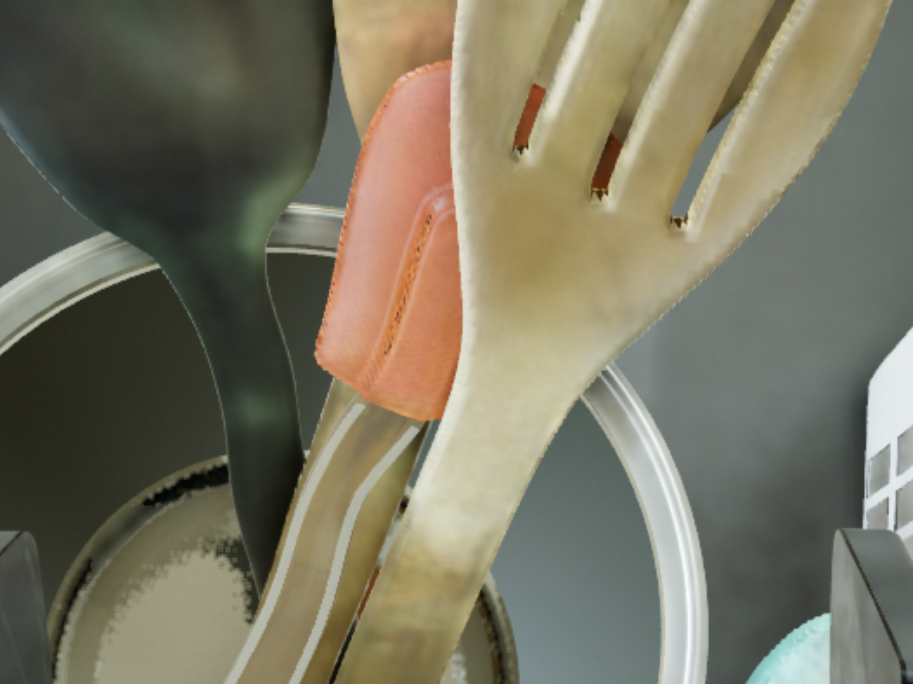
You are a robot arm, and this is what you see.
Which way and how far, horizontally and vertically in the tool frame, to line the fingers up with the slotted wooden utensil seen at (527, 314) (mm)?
Shift 7 millimetres right and 12 millimetres up.

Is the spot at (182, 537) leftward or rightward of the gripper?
It's left for the spot at (182, 537).

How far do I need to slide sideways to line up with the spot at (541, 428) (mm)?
Close to 9 millimetres right.

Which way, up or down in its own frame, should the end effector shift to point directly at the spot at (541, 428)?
Move down.

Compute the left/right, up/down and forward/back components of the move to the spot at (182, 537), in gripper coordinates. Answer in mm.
It's 90 millimetres left, 80 millimetres down and 221 millimetres forward.

